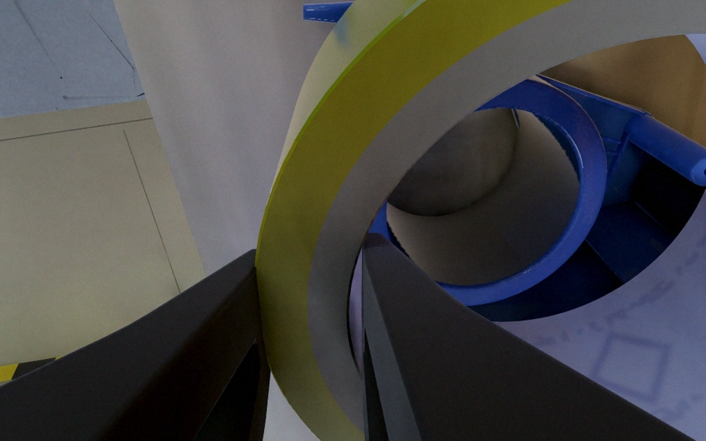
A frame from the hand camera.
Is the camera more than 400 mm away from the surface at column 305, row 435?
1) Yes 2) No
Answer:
2)
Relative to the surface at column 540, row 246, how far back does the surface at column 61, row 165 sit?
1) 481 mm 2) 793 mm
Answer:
2)
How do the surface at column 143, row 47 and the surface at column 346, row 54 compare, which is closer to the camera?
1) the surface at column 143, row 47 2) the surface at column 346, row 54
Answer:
2)
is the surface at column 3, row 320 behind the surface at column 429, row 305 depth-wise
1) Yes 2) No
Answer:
1)
